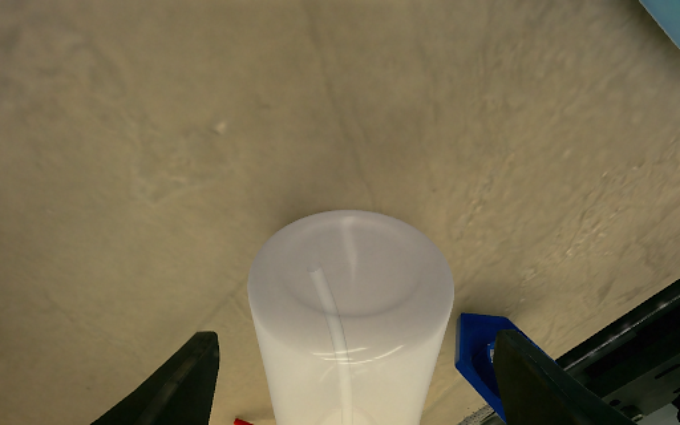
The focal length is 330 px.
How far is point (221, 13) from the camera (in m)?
0.08
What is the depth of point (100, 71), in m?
0.08
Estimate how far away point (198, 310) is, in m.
0.13
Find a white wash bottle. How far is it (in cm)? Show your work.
Position in the image: (345, 300)
Endpoints: (252, 317), (450, 317)
Size in the image = 450 - 252 = 198 px
Physical size ~ 4.8 cm
Depth = focal length * physical size / size in the image = 330 * 4.8 / 198 = 8.0 cm
